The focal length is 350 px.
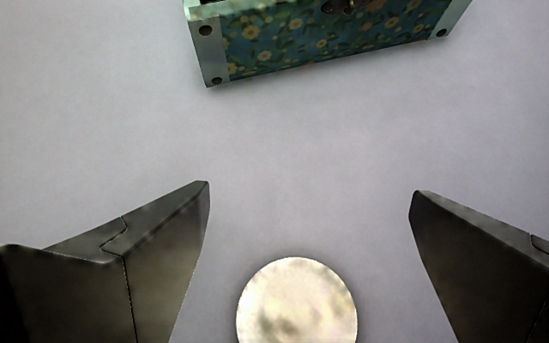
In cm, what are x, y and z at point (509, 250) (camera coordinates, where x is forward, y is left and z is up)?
(6.9, -4.6, -1.5)

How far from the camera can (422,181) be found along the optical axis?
0.653 ft

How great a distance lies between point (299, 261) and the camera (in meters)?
0.174

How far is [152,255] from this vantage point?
0.070m

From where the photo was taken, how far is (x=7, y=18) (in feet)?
0.754

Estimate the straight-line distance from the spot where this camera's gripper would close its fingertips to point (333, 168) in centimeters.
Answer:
9.2

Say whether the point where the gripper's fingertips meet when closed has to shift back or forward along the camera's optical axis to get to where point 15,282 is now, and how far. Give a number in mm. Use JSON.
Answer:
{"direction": "back", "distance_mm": 74}

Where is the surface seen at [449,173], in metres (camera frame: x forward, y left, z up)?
(0.201, -0.099, -0.001)

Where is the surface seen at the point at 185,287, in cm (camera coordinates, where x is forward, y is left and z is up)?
(9.1, 2.3, -3.0)

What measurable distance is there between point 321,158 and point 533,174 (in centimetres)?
12.1

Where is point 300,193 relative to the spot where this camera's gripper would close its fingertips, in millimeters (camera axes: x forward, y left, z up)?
(84, -3, -3)

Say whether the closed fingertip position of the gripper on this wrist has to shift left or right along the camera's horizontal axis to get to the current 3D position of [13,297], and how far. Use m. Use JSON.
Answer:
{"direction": "left", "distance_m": 0.039}

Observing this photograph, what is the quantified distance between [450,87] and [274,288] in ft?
0.530

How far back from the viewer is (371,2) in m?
0.183

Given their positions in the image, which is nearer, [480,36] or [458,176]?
[458,176]

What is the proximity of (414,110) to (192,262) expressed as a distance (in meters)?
0.171

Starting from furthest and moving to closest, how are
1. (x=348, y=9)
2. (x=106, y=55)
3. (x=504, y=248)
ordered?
(x=106, y=55), (x=348, y=9), (x=504, y=248)

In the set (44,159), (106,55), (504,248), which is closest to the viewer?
(504,248)

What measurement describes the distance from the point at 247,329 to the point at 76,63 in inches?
7.33

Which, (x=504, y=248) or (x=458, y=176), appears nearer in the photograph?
(x=504, y=248)

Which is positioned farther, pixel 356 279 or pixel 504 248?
pixel 356 279

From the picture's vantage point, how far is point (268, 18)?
0.175 metres

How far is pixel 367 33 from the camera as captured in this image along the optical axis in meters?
0.207

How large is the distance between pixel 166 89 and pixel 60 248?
169 mm

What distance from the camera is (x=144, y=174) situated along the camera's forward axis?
19.7cm

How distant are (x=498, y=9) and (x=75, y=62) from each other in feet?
0.918

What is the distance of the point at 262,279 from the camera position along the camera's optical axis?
170 millimetres
